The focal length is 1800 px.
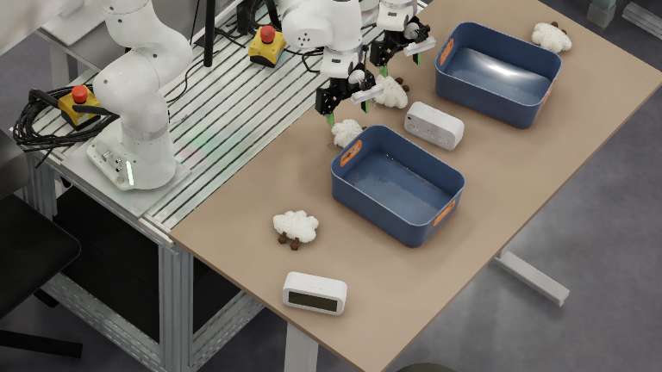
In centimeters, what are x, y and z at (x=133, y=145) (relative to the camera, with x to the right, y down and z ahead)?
(-46.4, -9.4, 422.0)

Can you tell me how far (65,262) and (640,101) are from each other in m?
1.50

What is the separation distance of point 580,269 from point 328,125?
1.21 meters

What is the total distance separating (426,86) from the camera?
4419 millimetres

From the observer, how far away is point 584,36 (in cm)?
456.4

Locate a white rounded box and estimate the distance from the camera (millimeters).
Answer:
[440, 129], 4250 millimeters

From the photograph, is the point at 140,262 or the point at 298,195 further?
the point at 140,262

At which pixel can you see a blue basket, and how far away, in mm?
(520, 83), 4427 mm

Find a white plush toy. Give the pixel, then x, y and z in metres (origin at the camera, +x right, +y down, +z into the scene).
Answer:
(303,226), at (-0.061, 0.093, 4.066)

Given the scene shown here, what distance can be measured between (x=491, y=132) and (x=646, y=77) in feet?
1.47

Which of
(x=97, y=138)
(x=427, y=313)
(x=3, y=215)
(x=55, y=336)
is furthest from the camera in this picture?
(x=55, y=336)

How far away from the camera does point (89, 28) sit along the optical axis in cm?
458.2

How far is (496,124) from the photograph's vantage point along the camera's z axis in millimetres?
4354

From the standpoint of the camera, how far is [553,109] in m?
4.40

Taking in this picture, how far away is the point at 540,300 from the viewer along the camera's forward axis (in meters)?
5.12

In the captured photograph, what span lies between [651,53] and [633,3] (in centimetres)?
18.2

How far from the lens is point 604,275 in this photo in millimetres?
5196

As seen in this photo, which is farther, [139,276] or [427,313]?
[139,276]

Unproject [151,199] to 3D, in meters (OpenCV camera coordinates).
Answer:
(-0.431, 0.032, 4.308)

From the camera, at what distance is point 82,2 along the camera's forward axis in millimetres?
4626
